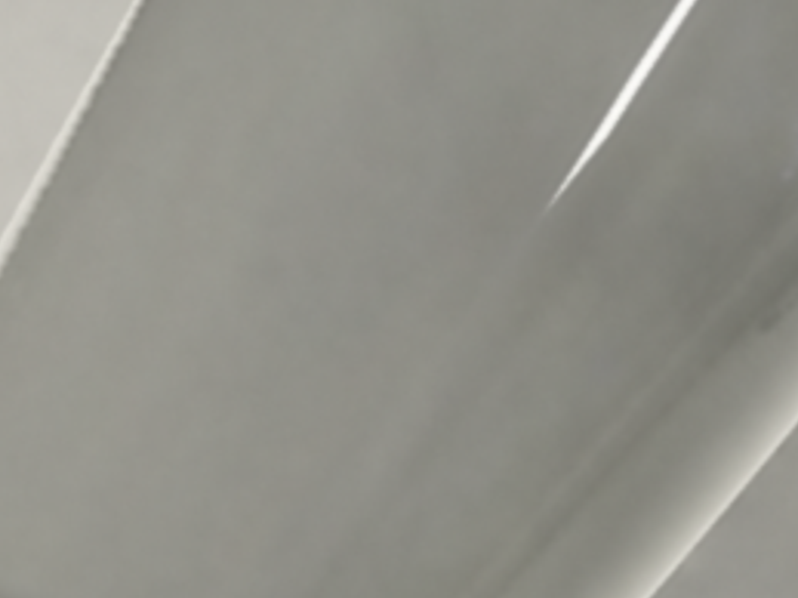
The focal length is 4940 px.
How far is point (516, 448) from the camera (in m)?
0.473
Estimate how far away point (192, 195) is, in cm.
47.8
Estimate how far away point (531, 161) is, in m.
0.479
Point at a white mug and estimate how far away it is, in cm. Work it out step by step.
Position in the image: (420, 365)
Edges: (22, 197), (663, 582)
Span in the image = sqrt((663 - 22)**2 + (582 - 197)**2) = 748 px
Real span ~ 7.5 cm
Depth = focal length * real span / span in the image = 4940 * 7.5 / 748 = 49.5 cm
